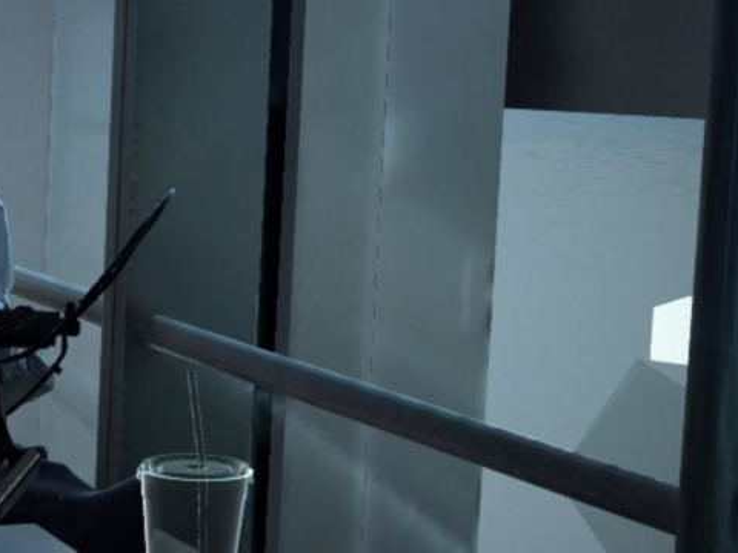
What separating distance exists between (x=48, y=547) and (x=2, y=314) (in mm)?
266

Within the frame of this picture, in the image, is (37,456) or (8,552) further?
(8,552)

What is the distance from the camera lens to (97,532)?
76.84 inches

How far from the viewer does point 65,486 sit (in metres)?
2.073

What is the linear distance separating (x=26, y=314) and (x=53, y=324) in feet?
0.074

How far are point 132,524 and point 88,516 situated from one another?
0.051 meters

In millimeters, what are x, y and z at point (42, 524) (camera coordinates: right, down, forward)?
(-300, 228, 1978)

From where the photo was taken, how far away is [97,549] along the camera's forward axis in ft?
6.327

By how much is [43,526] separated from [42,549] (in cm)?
8.9

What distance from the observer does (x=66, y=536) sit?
1.950m

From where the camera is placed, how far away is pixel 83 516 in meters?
1.983

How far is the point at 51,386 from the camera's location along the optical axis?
1855 mm

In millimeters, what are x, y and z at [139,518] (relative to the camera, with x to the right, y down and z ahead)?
(-209, 220, 1957)

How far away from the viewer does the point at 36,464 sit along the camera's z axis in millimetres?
1756

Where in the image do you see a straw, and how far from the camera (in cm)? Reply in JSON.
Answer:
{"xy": [199, 440], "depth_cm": 175.3}

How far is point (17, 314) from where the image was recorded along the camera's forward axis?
68.16 inches

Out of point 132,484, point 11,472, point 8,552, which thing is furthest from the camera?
point 132,484
